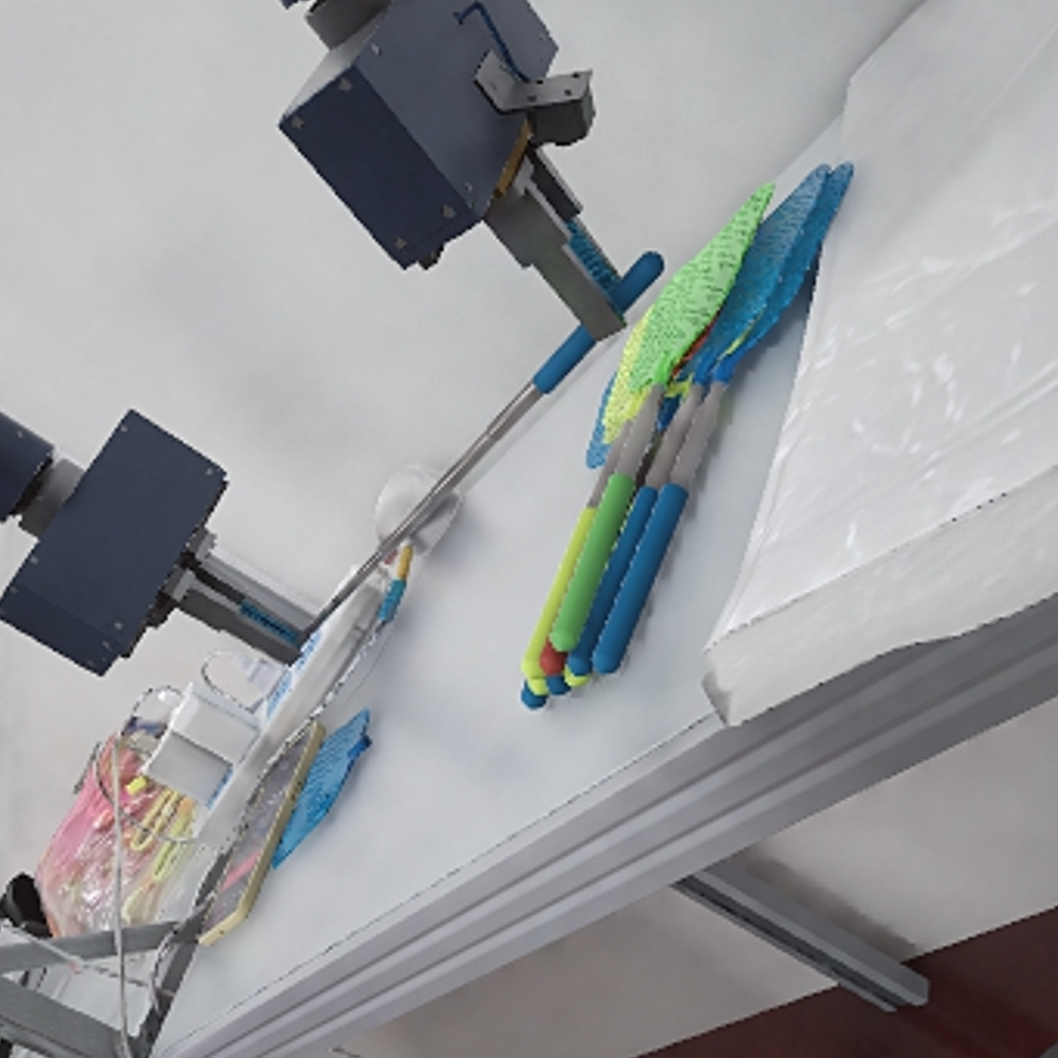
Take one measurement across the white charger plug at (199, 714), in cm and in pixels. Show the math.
Actual size: about 7.6 cm
Opposite edges: (161, 692), (250, 743)
Apparent size = sqrt((250 - 161)^2 + (743 - 692)^2) = 103 px
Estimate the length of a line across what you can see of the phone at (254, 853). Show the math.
Actual size: about 16.6 cm
Opposite edges: (215, 942), (311, 726)
Apparent size = sqrt((311 - 215)^2 + (942 - 726)^2) = 236 px
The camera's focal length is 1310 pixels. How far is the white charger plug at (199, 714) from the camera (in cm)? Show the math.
Depth = focal length * actual size / apparent size = 1310 * 7.6 / 103 = 96.7 cm
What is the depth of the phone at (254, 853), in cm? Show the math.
Depth = focal length * actual size / apparent size = 1310 * 16.6 / 236 = 92.1 cm
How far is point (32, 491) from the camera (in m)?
0.780
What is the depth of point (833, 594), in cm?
40.1
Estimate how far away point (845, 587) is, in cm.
39.7
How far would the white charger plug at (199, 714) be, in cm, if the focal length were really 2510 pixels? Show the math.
Depth = focal length * actual size / apparent size = 2510 * 7.6 / 103 = 185.2 cm
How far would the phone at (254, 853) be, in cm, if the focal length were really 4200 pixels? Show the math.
Depth = focal length * actual size / apparent size = 4200 * 16.6 / 236 = 295.4 cm
